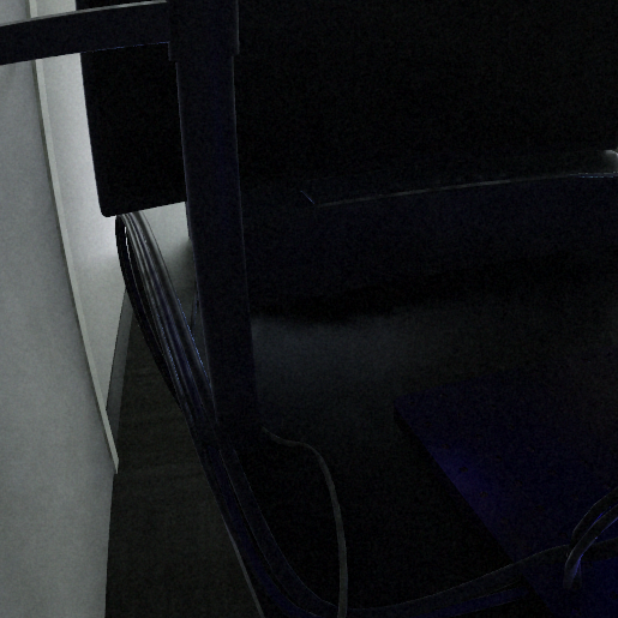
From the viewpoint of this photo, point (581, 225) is 30 inches away.
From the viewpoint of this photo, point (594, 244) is 31 inches away.
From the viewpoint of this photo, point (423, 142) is 29 inches away.
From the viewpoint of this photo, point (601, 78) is 30 inches away.
